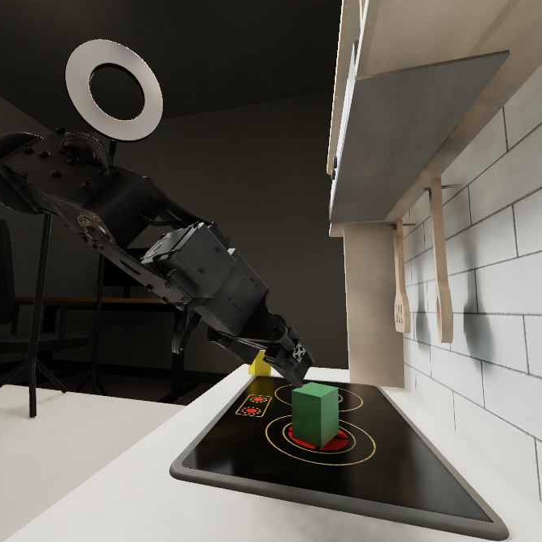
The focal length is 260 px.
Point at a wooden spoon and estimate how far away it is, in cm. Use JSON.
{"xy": [437, 224], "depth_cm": 23.7}
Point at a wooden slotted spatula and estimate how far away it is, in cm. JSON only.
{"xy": [404, 305], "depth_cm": 32.8}
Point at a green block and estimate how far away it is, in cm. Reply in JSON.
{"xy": [318, 426], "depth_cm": 21.0}
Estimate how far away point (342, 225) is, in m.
0.447
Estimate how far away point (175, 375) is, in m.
1.984
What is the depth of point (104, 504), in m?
0.148
